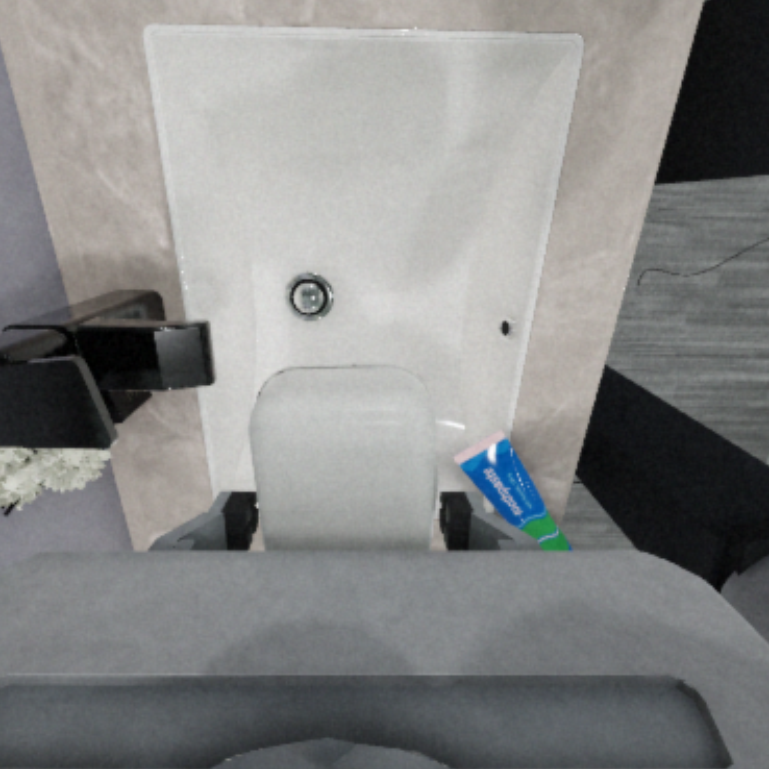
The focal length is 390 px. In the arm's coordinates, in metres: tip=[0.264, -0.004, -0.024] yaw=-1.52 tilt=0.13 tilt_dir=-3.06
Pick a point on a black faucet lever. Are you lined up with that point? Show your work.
Black faucet lever: at (9, 403)
Going straight down, the gripper lands at: (349, 476)
Offset right in the image ≈ -0.175 m
Offset up in the image ≈ 0.026 m
Image right, in the arm's axes = (cos(yaw), sin(yaw)) = (cos(-1.52), sin(-1.52)) = (0.051, -0.999)
Image up, in the arm's axes = (-sin(yaw), cos(yaw)) = (0.999, 0.051)
Move = offset right × image right + offset up × image up = -0.175 × (0.051, -0.999) + 0.026 × (0.999, 0.051) = (0.017, 0.176) m
New position = tip + move = (0.264, -0.004) + (0.017, 0.176) = (0.281, 0.172) m
Distance to move = √(0.017² + 0.176²) = 0.177 m
Lined up (within 0.02 m)? 0.177 ≥ 0.02, so no
